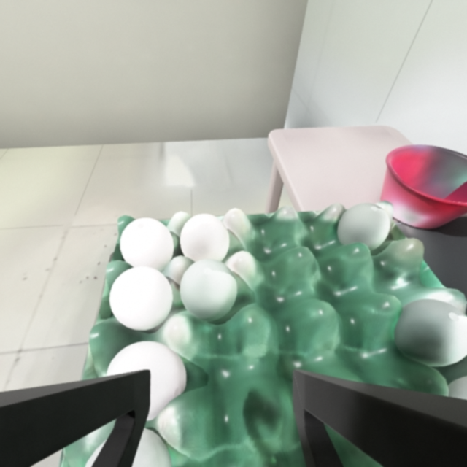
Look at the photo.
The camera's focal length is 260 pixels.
<question>Tell me the distance from the viewpoint to the point at (95, 358). (Unit: centimeters)</question>
<answer>~16 centimetres.</answer>
<question>For the fingers to point straight at the point at (199, 424), how much horizontal and vertical travel is needed in centimeters?</question>
<answer>1 centimetre left / 5 centimetres down.</answer>
<question>How far left or right should I steer the arm to line up with the egg located at (149, 303) in centimeters?</question>
<answer>5 centimetres left.</answer>
<question>Quick one: fingertip distance to the point at (354, 311) in centimeters?</question>
<answer>~15 centimetres.</answer>
<question>Does reaching the point at (95, 358) mean moving the hand left or right?</question>
<answer>Left.</answer>
<question>Along the approach axis only, how far from the fingertips to the egg located at (149, 303) in centimeters?</question>
<answer>~8 centimetres.</answer>
<question>How far is the point at (199, 424) beyond where the jaws currently end, along the gripper axis in centimeters?</question>
<answer>~5 centimetres.</answer>
